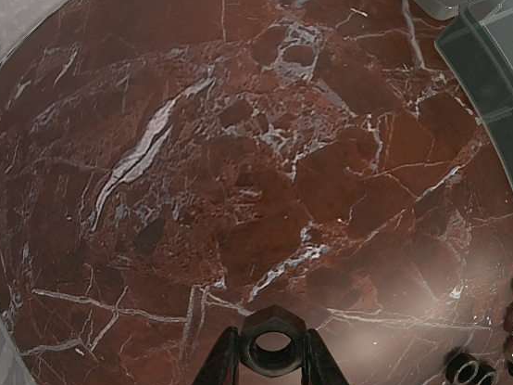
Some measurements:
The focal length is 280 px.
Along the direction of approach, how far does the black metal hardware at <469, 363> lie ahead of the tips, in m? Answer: 0.012 m
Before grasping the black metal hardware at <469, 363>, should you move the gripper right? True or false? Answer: True
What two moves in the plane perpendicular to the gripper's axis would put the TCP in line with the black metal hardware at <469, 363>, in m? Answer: Right: 0.143 m, then down: 0.075 m
